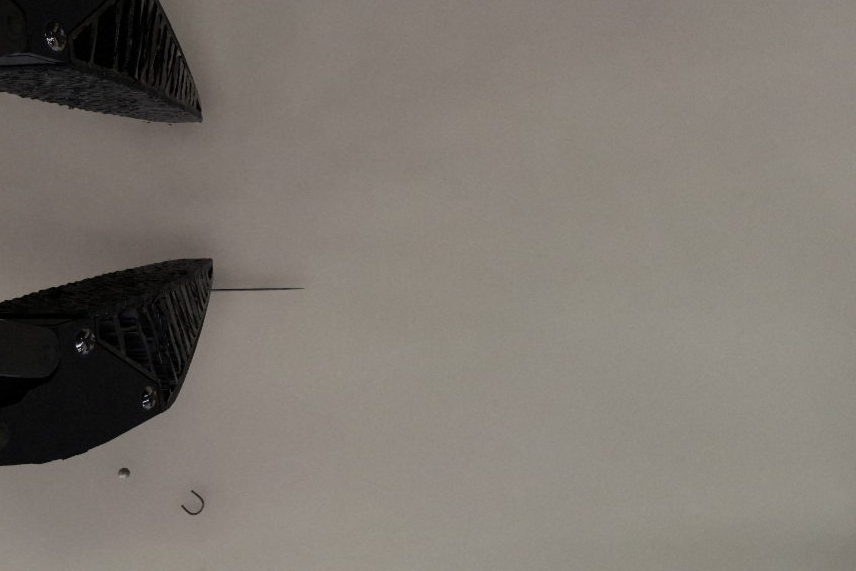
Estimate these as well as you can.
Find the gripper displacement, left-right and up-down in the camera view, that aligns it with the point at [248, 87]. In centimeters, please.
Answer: 1 centimeter right, 3 centimeters up.
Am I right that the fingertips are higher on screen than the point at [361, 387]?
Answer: Yes.
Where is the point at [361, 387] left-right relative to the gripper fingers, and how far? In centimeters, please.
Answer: 4 centimeters right.
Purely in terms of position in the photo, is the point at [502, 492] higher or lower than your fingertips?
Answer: In the photo, the point at [502, 492] appears lower than the fingertips.
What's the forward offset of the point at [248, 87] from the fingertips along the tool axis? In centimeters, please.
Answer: 2 centimeters.
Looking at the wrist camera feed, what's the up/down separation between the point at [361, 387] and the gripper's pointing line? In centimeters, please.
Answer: 6 centimeters down.
